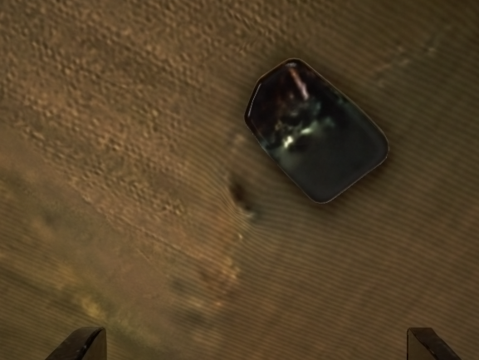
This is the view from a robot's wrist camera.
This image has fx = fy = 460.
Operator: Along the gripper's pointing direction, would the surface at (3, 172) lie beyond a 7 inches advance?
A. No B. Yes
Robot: A. No
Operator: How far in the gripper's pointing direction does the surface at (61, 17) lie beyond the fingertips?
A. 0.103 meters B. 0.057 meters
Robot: A. 0.103 meters
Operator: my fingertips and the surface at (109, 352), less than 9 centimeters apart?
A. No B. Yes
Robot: A. No
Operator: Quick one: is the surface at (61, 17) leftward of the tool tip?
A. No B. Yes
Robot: B. Yes
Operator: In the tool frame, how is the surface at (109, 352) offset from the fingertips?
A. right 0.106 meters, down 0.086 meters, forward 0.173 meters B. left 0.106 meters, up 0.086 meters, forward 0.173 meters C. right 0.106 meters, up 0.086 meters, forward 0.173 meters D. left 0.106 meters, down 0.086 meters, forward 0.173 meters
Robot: D. left 0.106 meters, down 0.086 meters, forward 0.173 meters
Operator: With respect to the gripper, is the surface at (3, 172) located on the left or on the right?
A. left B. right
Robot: A. left
